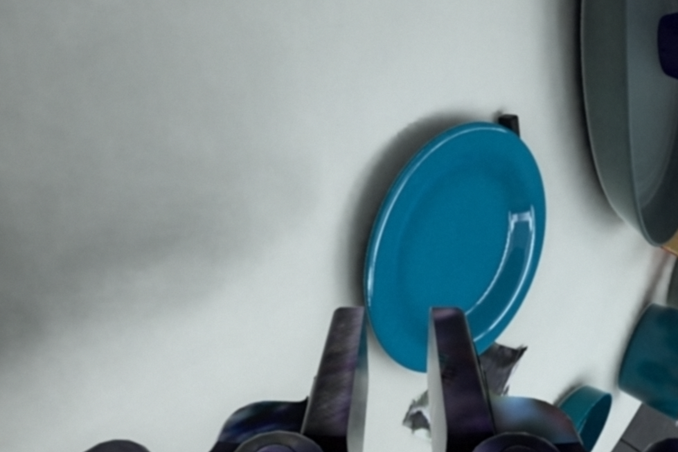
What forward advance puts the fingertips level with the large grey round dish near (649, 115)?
In the gripper's forward direction, the gap from the tips to the large grey round dish near (649, 115) measures 20.8 centimeters.
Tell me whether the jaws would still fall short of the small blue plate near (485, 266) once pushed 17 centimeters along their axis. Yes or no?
No.
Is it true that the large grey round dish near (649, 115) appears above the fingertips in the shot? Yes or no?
Yes.
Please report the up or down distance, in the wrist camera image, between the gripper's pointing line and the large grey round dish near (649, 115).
The gripper-frame vertical offset from the gripper line to the large grey round dish near (649, 115) comes out to 5.2 centimeters up.
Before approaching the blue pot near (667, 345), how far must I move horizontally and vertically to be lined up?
Pointing the fingers straight at the blue pot near (667, 345) calls for a shift of 26.3 centimeters right and 15.7 centimeters down.
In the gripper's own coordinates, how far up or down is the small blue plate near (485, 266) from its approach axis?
The gripper's vertical error to the small blue plate near (485, 266), expressed in its own frame, is 1.8 centimeters down.
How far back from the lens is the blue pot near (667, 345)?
Relative to the camera, the blue pot near (667, 345) sits at a depth of 35.3 centimeters.
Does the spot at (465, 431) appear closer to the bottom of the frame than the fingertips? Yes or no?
Yes.
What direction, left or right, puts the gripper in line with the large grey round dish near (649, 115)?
Relative to the end effector, the large grey round dish near (649, 115) falls on the right.
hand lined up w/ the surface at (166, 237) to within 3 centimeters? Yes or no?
No.
